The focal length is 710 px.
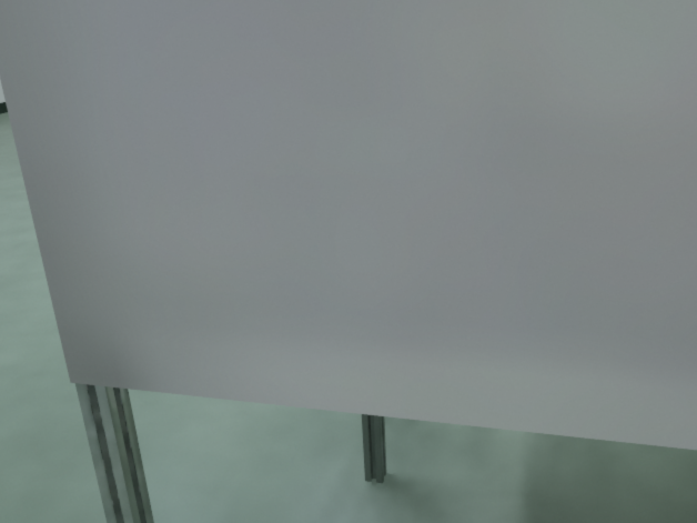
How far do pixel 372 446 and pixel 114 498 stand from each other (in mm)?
912

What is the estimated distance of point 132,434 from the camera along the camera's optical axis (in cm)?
63.8

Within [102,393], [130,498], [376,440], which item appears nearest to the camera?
[102,393]

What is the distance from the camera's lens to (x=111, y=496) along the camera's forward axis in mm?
644

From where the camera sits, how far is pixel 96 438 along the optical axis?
62.0 cm

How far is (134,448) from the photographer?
64.3cm

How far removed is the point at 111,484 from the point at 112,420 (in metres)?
0.078

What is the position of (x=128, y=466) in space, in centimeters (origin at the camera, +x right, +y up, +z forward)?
(-19.6, -18.3, 63.4)

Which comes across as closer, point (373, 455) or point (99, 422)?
point (99, 422)

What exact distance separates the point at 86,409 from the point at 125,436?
0.159 feet

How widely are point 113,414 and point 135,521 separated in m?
0.114

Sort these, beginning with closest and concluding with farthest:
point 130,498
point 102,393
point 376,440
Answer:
point 102,393 → point 130,498 → point 376,440

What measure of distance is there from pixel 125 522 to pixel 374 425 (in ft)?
2.845

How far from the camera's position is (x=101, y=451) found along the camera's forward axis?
2.057 ft

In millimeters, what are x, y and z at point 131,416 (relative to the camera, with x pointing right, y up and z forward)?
(-193, -139, 636)

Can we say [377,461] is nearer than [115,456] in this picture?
No

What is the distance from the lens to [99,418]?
0.622 metres

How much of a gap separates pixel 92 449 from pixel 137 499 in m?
0.073

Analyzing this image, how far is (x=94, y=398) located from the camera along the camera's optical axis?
615 millimetres

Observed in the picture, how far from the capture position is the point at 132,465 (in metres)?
0.651

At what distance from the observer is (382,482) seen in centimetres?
151.6

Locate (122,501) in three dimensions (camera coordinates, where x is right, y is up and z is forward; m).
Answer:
(-0.203, -0.216, 0.640)
